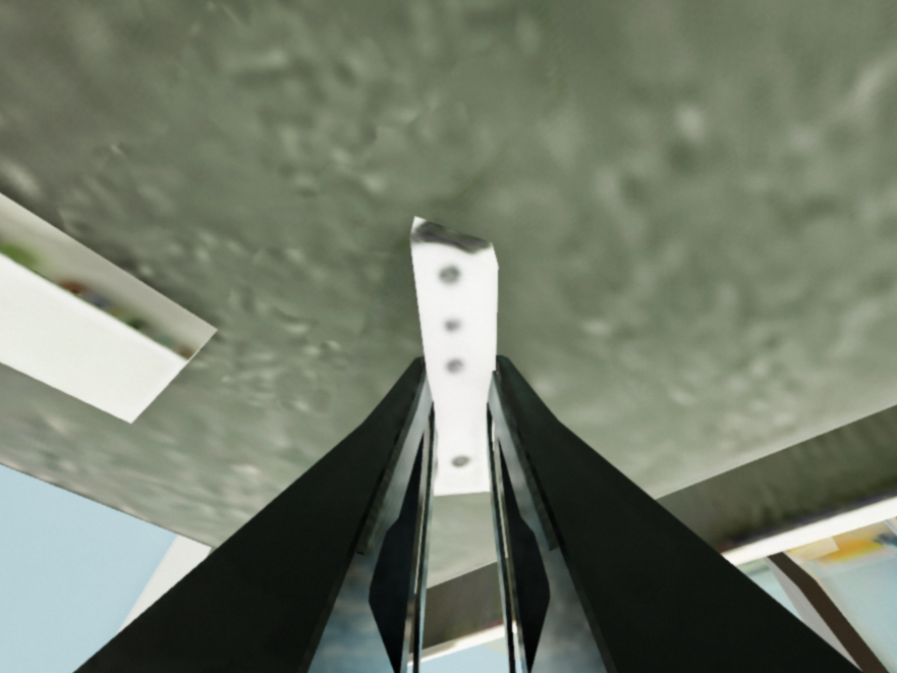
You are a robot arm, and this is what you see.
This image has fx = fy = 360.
Please state the horizontal and vertical adjustment that aligns the gripper's axis with the long white bar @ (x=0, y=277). Tell me briefly.
=> 10.9 cm to the left and 3.0 cm up, roughly.
how far do I still have to push forward to be even with the long white bar
Answer in a sentence.
=> That'd be 0.5 cm.
